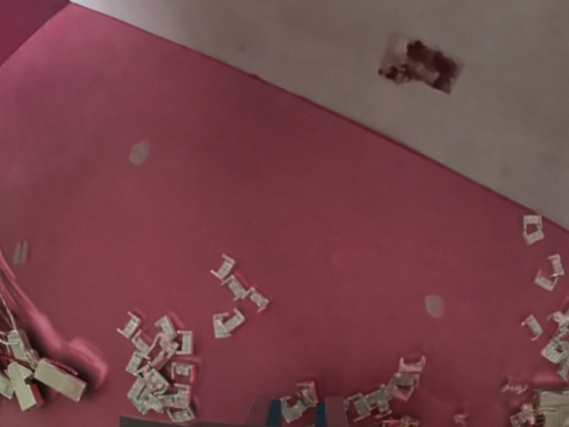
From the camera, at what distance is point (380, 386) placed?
178 millimetres

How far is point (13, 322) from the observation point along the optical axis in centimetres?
18.8

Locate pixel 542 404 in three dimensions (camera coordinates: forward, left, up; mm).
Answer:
(151, -113, -90)

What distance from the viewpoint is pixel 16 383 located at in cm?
17.5

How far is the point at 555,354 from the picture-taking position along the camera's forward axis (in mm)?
167

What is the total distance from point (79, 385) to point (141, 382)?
31 mm

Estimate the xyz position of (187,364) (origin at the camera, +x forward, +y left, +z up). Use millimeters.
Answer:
(184, 46, -70)

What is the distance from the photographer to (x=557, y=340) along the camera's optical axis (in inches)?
6.73

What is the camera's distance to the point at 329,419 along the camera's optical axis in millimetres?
116

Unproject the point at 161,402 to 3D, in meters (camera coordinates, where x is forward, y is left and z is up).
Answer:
(0.174, 0.057, -0.087)

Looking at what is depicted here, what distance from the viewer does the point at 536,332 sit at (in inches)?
6.96

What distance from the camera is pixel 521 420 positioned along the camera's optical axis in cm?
15.6

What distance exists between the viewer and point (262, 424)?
0.114 meters
